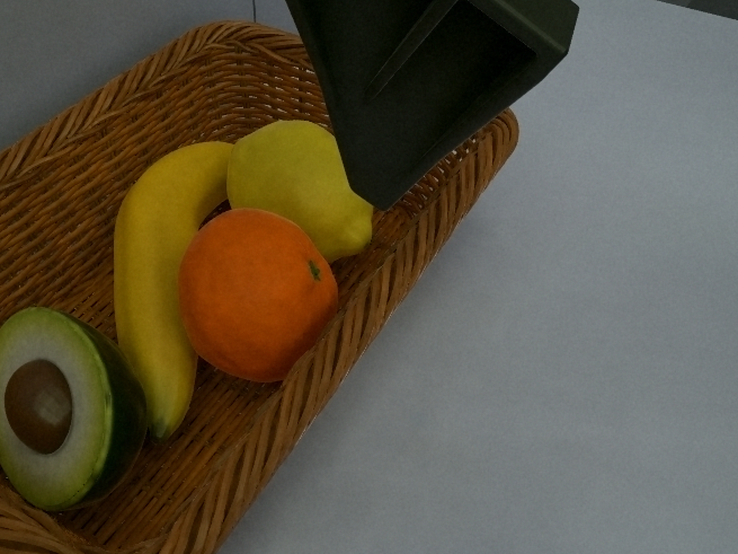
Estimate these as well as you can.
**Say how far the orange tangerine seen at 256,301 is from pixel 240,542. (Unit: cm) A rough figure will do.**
9 cm

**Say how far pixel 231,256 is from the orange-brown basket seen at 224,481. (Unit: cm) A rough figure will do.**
9 cm

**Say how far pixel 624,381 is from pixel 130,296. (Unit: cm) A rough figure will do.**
22 cm

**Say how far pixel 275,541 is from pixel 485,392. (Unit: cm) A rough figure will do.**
11 cm

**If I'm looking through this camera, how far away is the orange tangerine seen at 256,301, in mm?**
288 mm

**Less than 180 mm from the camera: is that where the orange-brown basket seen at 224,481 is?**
No

